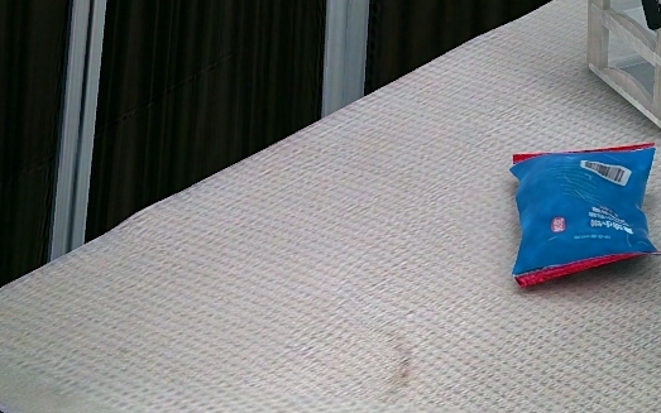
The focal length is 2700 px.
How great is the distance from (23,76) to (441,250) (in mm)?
572

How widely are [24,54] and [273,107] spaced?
0.567 m

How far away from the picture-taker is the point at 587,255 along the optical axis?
7.181ft

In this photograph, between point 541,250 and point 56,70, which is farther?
point 56,70

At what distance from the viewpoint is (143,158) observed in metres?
2.906

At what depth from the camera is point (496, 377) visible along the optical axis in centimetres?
208.5

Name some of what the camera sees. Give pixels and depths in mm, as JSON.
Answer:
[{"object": "blue packet", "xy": [557, 226], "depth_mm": 2210}]

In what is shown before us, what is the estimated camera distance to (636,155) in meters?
2.300

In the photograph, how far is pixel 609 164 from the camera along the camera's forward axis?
2285mm

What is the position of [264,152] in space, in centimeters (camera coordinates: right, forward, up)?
(-5.9, 241.0, 4.8)

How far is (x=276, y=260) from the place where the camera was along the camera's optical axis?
224.2cm

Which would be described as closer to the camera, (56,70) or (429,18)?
(56,70)

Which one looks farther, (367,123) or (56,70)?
(56,70)

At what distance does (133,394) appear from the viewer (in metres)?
2.076

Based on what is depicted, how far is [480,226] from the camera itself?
228.2 centimetres

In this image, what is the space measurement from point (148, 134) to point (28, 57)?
0.976 feet

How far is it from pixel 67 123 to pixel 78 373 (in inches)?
25.86

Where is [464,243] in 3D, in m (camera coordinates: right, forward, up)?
(0.112, 2.260, -0.031)
